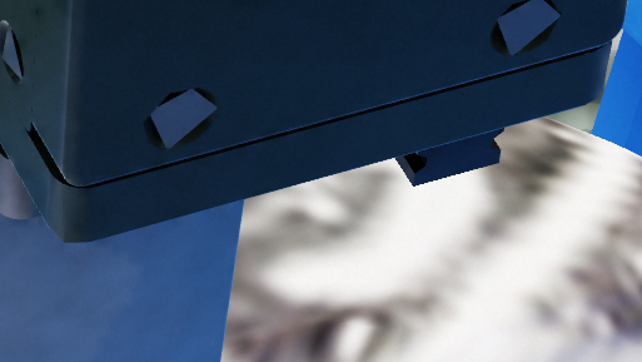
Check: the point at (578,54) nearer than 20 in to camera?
Yes

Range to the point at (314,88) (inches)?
Approx. 13.1 in

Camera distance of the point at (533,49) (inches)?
Approx. 13.4 in

